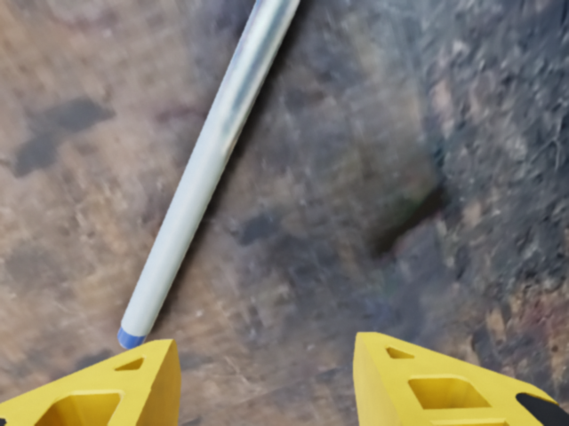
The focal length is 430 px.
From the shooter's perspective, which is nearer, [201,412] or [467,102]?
[467,102]

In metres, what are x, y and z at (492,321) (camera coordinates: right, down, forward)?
(0.075, 0.039, 0.154)

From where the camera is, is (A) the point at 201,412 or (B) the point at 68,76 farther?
(A) the point at 201,412

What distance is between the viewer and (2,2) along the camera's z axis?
98 mm

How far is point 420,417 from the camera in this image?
6.3cm

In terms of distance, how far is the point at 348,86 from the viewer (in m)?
0.114

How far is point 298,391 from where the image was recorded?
0.158 m

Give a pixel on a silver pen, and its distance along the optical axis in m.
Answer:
[240,79], 0.101 m

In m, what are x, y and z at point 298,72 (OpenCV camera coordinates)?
(0.004, -0.036, 0.111)

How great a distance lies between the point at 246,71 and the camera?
10.0 cm

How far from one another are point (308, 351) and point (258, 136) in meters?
0.079

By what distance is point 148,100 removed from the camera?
0.110m

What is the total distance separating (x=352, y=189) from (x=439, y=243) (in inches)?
1.41

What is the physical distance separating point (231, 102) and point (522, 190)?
93 millimetres

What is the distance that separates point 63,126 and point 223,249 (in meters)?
0.055

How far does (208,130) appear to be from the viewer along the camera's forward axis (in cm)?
10.6

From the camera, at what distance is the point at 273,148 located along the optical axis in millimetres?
119

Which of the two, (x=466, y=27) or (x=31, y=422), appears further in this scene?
(x=466, y=27)
